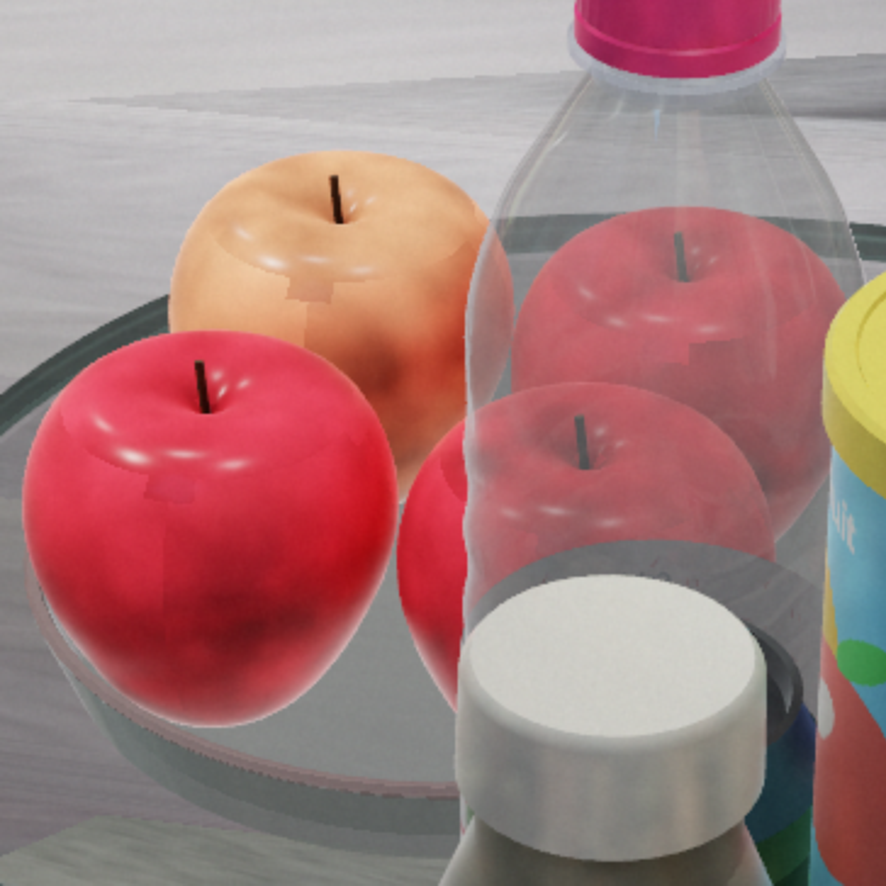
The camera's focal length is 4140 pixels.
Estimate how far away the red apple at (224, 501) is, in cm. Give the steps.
Physical span ≈ 7.1 cm
Edges: (78, 648), (348, 378)
Apparent span = √((348 - 78)² + (648 - 378)²) = 382 px
Distance from the camera = focal length · physical span / apparent span = 4140 · 7.1 / 382 = 76.9 cm
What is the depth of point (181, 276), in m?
0.840
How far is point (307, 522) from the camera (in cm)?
76.1
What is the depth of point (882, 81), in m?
1.911
